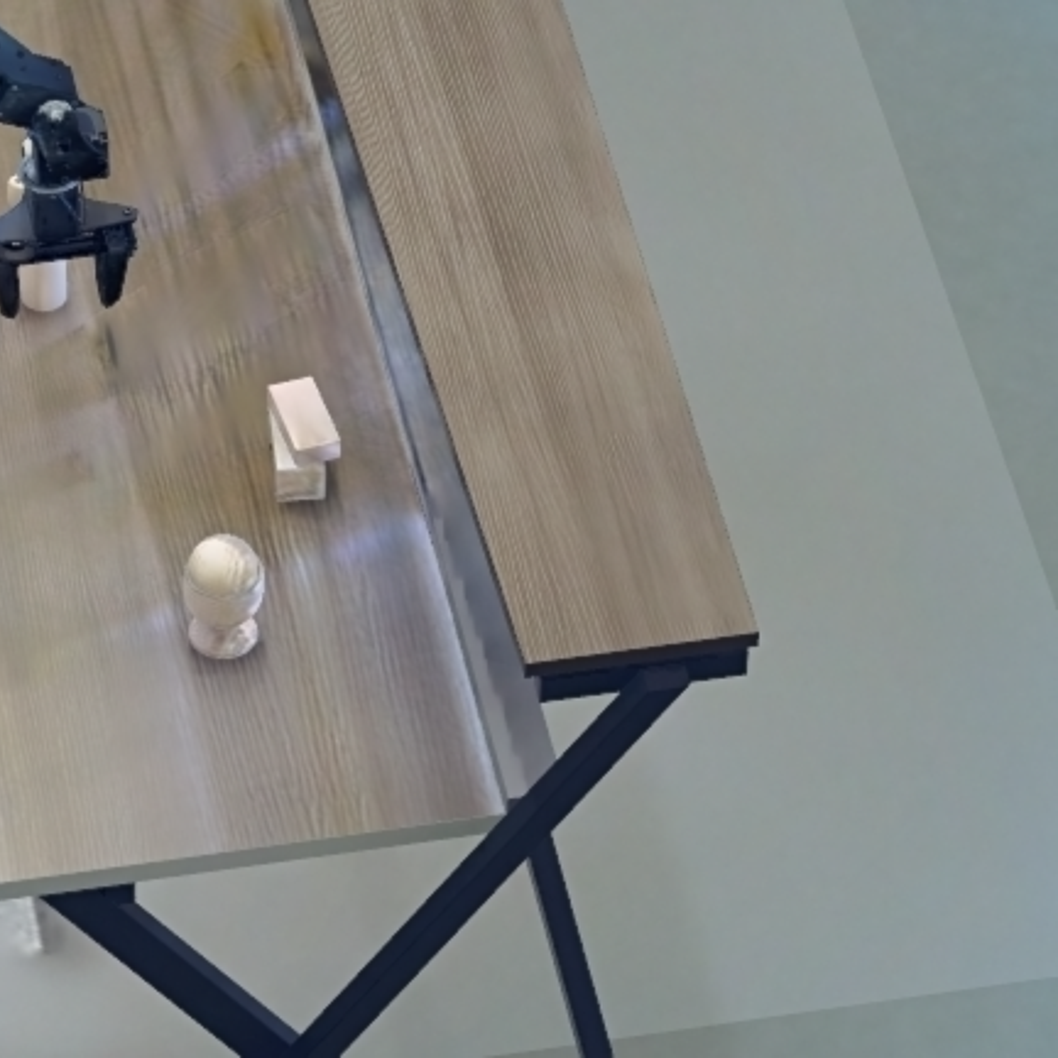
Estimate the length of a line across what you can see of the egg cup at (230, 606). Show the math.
Physical size ≈ 4.4 cm
Edge pixels: (186, 606), (258, 606)
Apparent size = 258 − 186 = 72 px
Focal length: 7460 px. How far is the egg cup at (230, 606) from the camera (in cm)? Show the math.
Depth = focal length × physical size / apparent size = 7460 × 4.4 / 72 = 455.9 cm
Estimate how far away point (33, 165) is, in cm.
455.8
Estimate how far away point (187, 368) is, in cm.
470.3
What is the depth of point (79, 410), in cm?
467.9
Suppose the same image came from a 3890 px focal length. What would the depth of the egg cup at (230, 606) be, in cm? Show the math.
Depth = focal length × physical size / apparent size = 3890 × 4.4 / 72 = 237.7 cm
